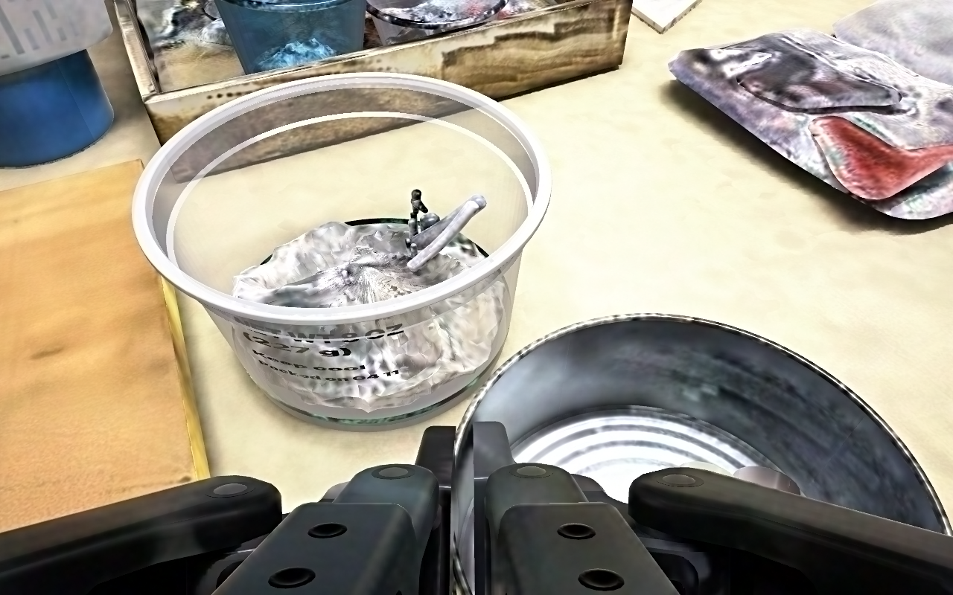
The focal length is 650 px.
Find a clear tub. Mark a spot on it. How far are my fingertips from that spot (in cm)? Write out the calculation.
Where the fingertips would meet: at (464, 476), depth ≈ 13.1 cm
Clear tub: at (359, 253), depth ≈ 22.2 cm
Forward = object depth - fingertip depth = 22.2 - 13.1 = 9.1 cm
Right of the fingertips ≈ -3.7 cm
Down from the fingertips ≈ -5.1 cm
Straight-line distance = √(forward² + right² + down²) = √(9.1² + (-3.7)² + (-5.1)²) = 11.1 cm
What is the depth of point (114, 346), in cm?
19.9
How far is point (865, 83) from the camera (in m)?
0.294
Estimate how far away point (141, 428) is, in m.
0.179
